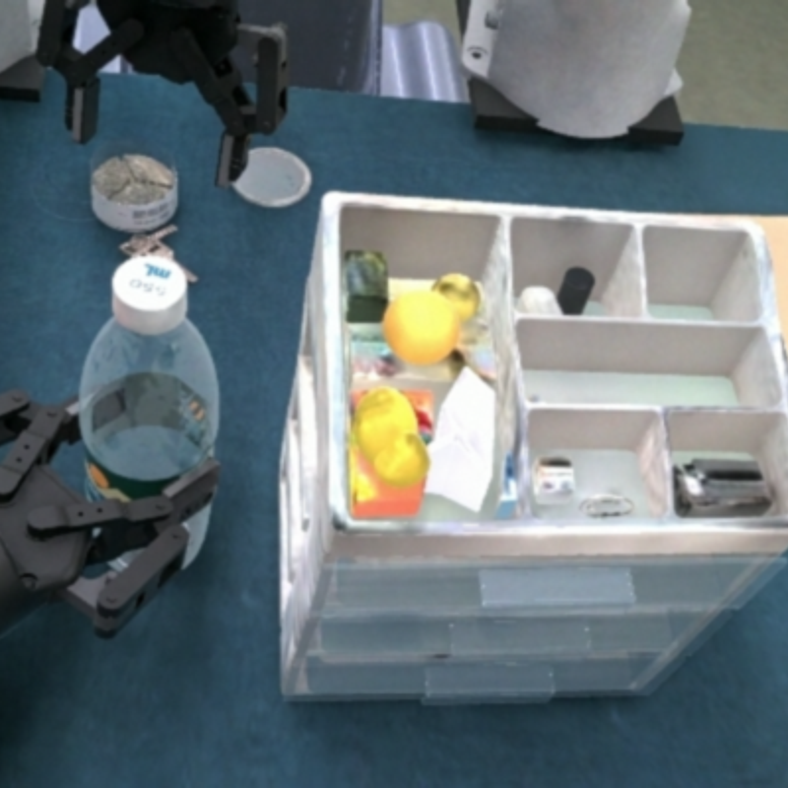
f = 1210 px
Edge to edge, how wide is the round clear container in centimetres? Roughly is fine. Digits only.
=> 6
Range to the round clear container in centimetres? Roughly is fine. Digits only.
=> 85
